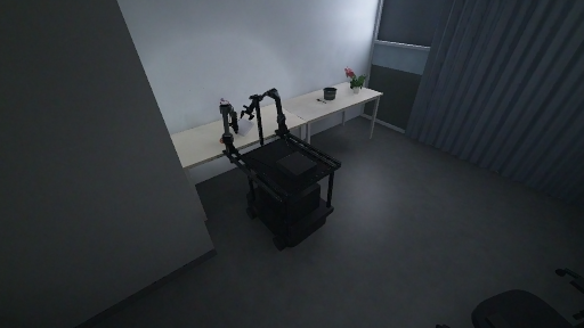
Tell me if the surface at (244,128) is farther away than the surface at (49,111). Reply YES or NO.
YES.
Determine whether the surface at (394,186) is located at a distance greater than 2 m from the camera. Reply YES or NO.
YES.
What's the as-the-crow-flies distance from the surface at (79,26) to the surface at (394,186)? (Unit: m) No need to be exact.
3.0 m.
